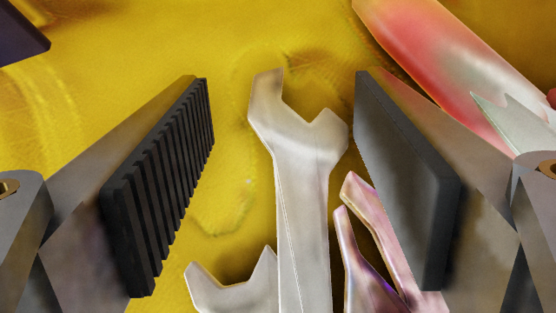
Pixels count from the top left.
### In the robot's wrist image, does the tool tip move up or down to aim at the spot at pixel 268,27?
[a] up [b] down
[a]

### How much up or down, in tool terms, separates the jaws' aim from the spot at pixel 241,65, in mm?
Up: 8 millimeters

### What lateral offset do the fingertips have to make up to be aligned with the spot at pixel 224,79, in mm?
Left: 19 millimeters

### How far should the end effector advance along its axis to be level with the spot at pixel 268,27?
[a] 23 millimeters [b] 40 millimeters
[a]

